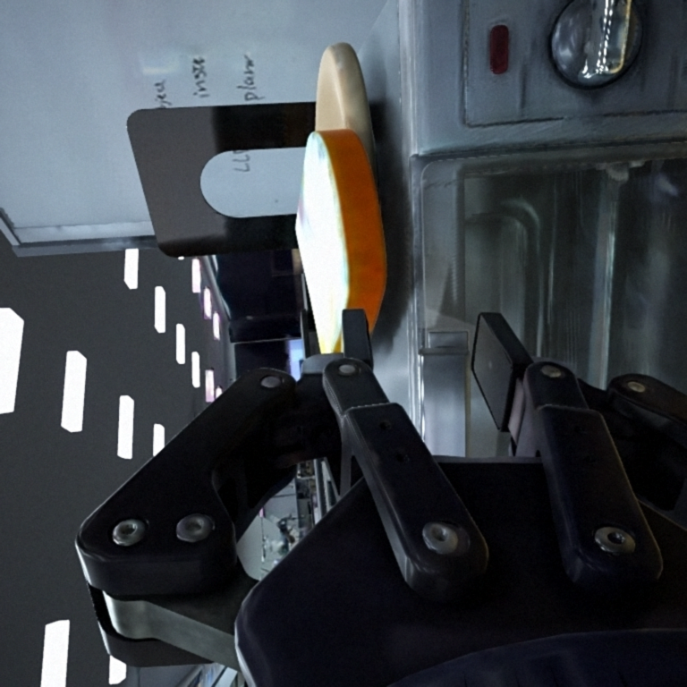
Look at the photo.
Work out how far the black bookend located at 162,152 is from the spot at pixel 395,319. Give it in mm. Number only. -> 217
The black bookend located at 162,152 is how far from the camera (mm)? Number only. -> 379
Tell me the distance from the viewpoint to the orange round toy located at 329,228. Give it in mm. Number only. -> 254
